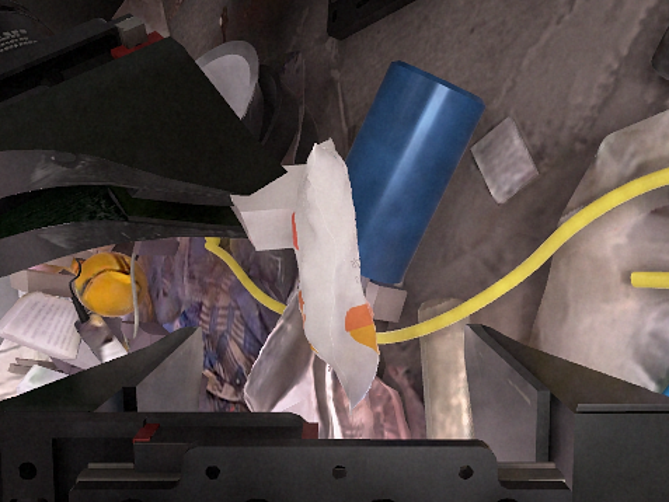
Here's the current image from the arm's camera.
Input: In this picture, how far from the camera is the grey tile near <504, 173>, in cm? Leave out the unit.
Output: 40.3
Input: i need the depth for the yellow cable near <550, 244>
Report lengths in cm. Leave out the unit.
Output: 32.3
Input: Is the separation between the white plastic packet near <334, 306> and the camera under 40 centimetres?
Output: yes
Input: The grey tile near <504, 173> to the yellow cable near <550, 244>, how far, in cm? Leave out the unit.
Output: 9.1
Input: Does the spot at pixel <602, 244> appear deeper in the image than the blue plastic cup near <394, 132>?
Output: no
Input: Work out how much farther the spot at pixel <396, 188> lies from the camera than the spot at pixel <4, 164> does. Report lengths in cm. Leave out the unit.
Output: 17.0
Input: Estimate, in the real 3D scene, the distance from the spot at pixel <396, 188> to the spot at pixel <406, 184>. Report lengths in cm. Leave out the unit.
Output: 0.6
